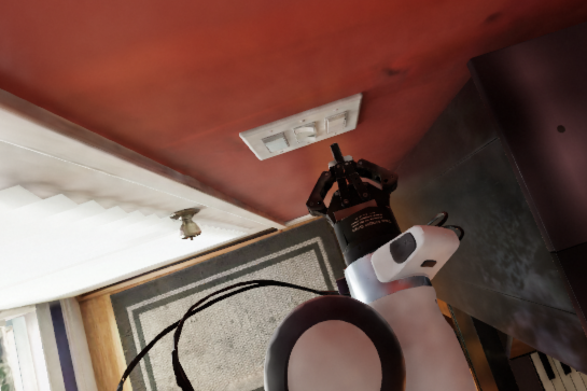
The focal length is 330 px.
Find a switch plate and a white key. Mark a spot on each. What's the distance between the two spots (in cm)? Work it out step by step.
Switch plate: pixel (287, 126), depth ≈ 44.7 cm
White key: pixel (544, 377), depth ≈ 81.2 cm
Difference across the image ≈ 80.4 cm
Depth difference = 81.2 - 44.7 = 36.5 cm
Distance = sqrt(difference across the image^2 + depth difference^2) = sqrt(80.4^2 + 36.5^2) = 88.3 cm
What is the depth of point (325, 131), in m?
0.512
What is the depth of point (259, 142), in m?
0.470
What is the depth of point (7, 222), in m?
0.447
